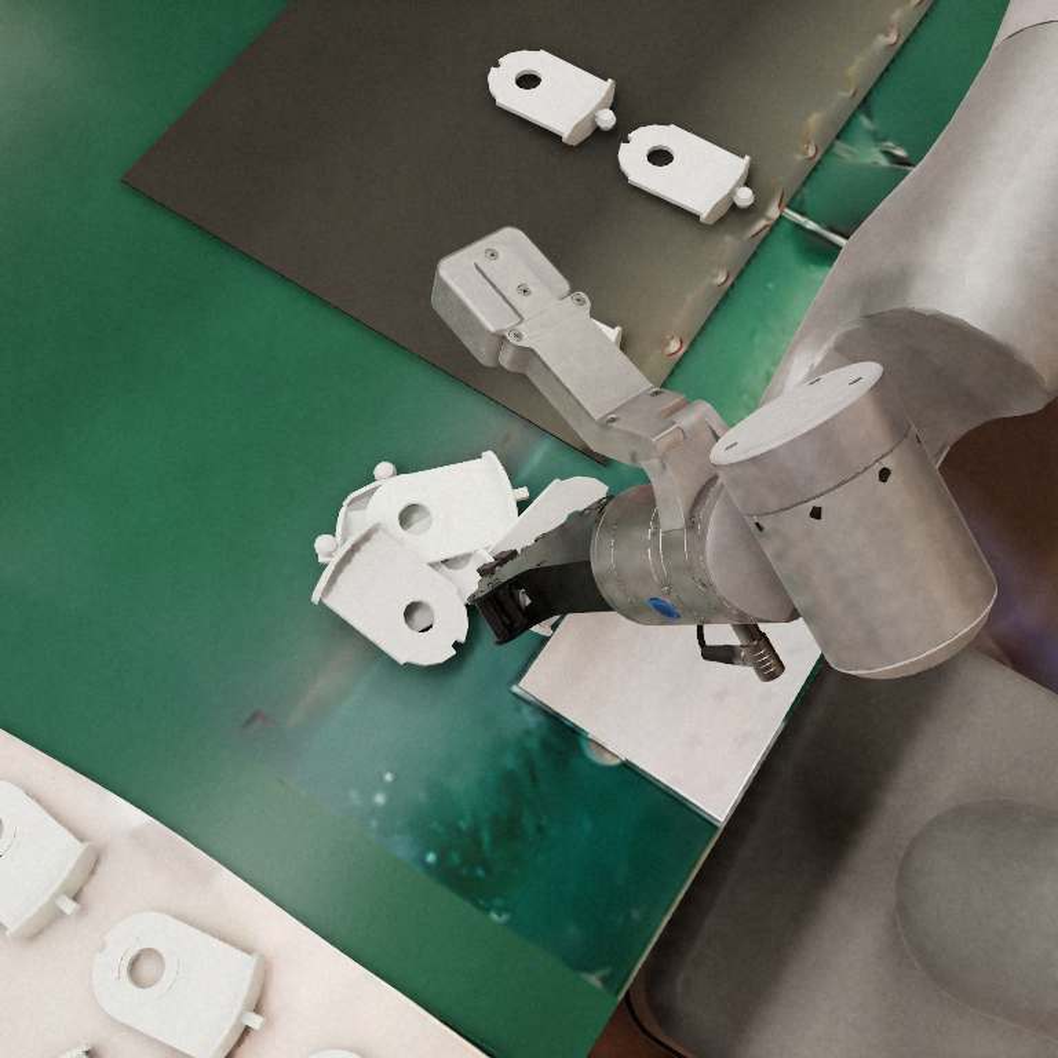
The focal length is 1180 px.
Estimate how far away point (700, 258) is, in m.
0.777
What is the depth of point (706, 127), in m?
0.816
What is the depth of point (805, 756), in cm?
112.1
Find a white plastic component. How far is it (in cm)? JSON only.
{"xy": [356, 572], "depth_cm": 65.1}
